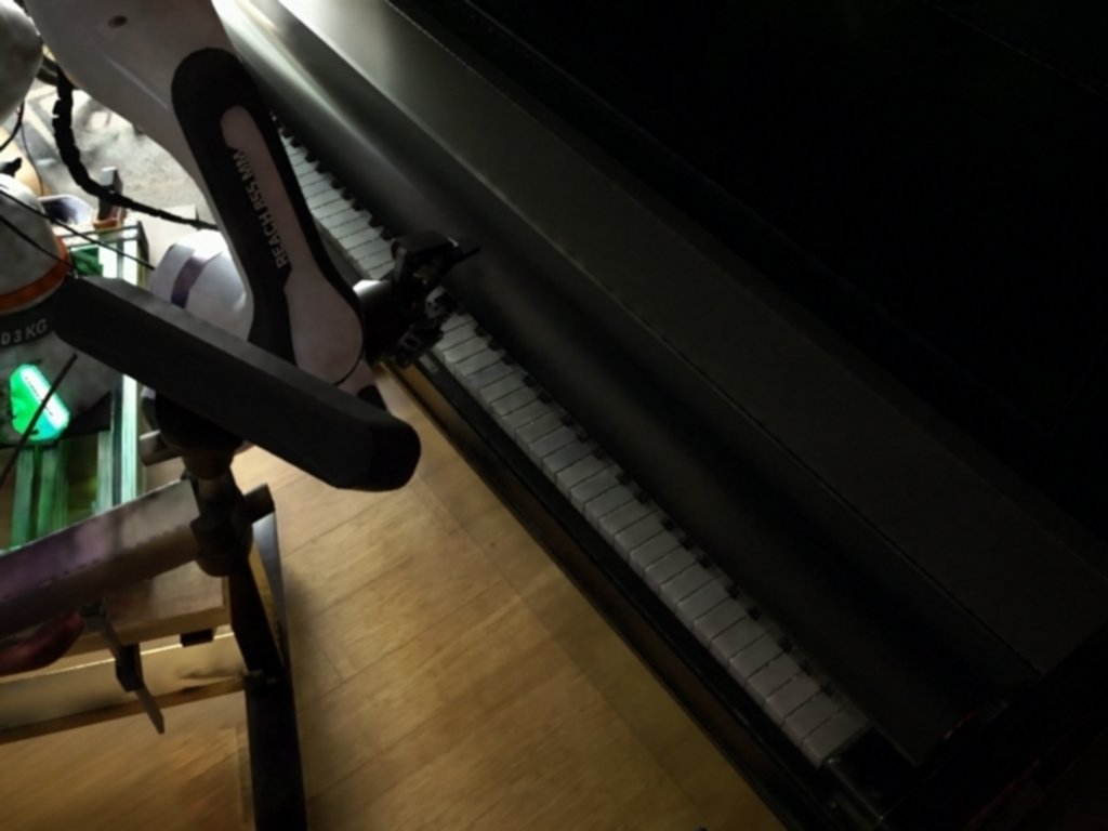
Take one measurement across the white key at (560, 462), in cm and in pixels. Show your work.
Physical size ~ 5.1 cm
Opposite edges: (546, 475), (582, 443)
Size in pixels = sqrt((582 - 546)**2 + (475 - 443)**2) = 48 px
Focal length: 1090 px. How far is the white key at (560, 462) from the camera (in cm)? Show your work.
Depth = focal length * physical size / size in pixels = 1090 * 5.1 / 48 = 115.8 cm
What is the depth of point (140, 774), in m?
1.68
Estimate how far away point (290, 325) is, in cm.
76.1
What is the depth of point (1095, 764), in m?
1.10
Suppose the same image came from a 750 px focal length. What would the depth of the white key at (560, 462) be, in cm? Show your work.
Depth = focal length * physical size / size in pixels = 750 * 5.1 / 48 = 79.7 cm
